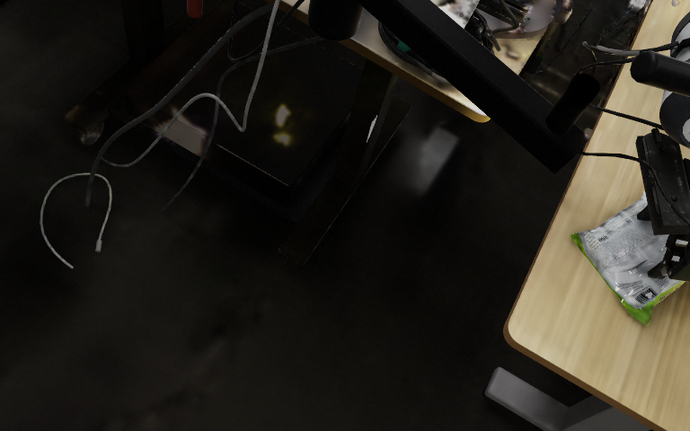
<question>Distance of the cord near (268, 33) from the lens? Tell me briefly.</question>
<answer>Roughly 0.80 metres from the viewpoint.</answer>
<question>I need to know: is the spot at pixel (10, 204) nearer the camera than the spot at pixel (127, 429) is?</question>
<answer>No.</answer>
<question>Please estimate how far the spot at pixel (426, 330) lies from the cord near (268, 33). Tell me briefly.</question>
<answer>Roughly 0.94 metres in a straight line.</answer>
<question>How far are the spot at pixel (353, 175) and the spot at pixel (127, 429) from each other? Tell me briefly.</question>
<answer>Close to 0.75 metres.</answer>
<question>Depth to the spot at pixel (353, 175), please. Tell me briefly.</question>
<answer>Around 1.52 metres.</answer>
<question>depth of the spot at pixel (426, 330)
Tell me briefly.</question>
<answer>I'd say 1.53 metres.</answer>
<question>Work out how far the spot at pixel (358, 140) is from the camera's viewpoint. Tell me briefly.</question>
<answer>1.41 metres from the camera.</answer>
